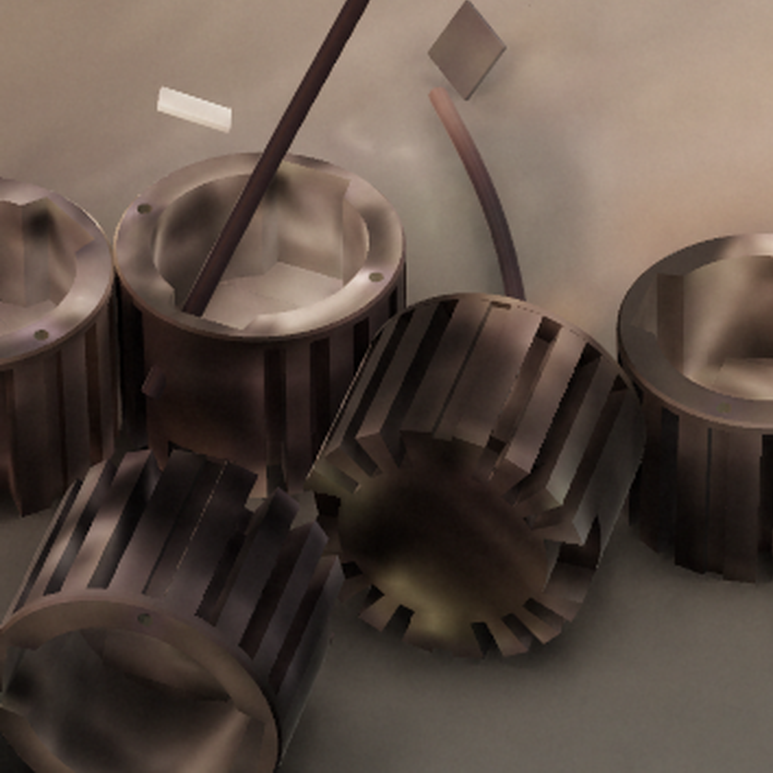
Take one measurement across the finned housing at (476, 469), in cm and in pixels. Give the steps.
Actual span ≈ 5.5 cm
Edges: (412, 609), (550, 312)
Span in the image = √((550 - 412)² + (609 - 312)²) = 327 px
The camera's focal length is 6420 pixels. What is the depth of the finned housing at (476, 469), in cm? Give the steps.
Distance from the camera = focal length × actual span / span in the image = 6420 × 5.5 / 327 = 108.0 cm
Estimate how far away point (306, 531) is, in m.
1.056
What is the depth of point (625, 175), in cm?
119.1
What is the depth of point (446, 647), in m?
1.091
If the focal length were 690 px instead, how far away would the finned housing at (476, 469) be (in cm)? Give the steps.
Distance from the camera = focal length × actual span / span in the image = 690 × 5.5 / 327 = 11.6 cm
